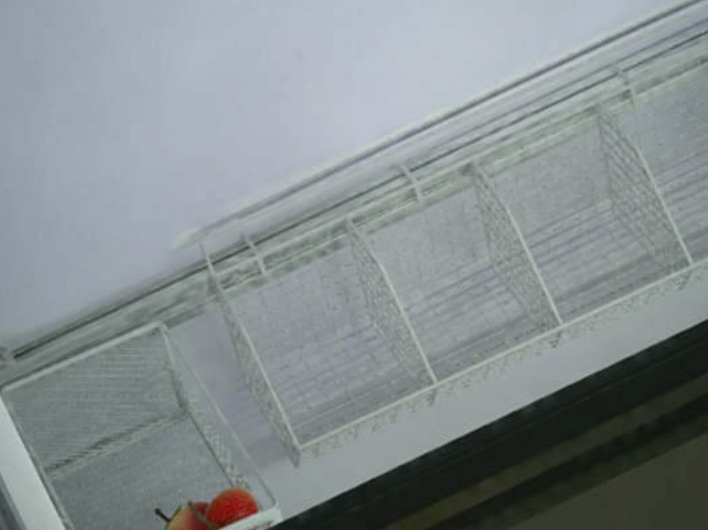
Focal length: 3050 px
d(the spot at pixel (58, 373), the white wire rack at (599, 110)) (centimeters) = 48
measured depth of the white mesh basket at (201, 425) (centimeters) = 238
depth of the white wire rack at (599, 110) (centimeters) = 242
